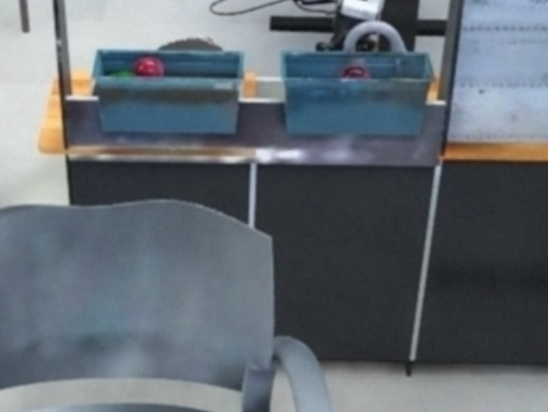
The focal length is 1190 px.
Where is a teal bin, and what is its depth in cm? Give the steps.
Location: (407, 108)
Edges: (284, 92), (427, 93)
Apparent size = √((427 - 284)² + (93 - 92)²) = 143 px
Actual size ≈ 24.3 cm
Distance from the camera = focal length · actual size / apparent size = 1190 · 24.3 / 143 = 202.2 cm
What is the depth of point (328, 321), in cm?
237.8
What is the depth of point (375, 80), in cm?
199.4
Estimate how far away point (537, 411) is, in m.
2.39
